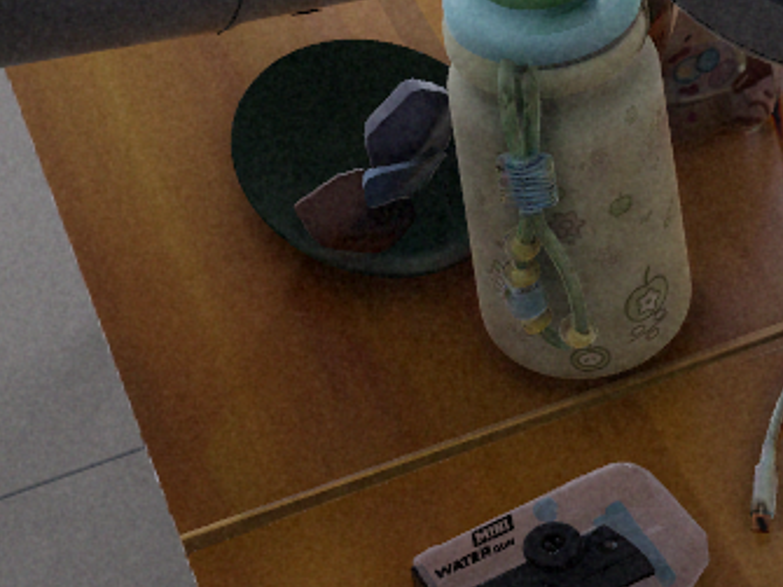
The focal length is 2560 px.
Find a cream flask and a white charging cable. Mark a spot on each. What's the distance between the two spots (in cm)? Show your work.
Cream flask: at (608, 216), depth ≈ 92.0 cm
White charging cable: at (767, 480), depth ≈ 92.2 cm
Offset across the image ≈ 11.1 cm
Depth offset = 92.2 - 92.0 = 0.2 cm
Straight-line distance = √(offset across the image² + depth offset²) = √(11.1² + 0.2²) = 11.1 cm
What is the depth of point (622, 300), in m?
0.946
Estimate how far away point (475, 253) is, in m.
0.961
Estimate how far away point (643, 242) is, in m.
0.936
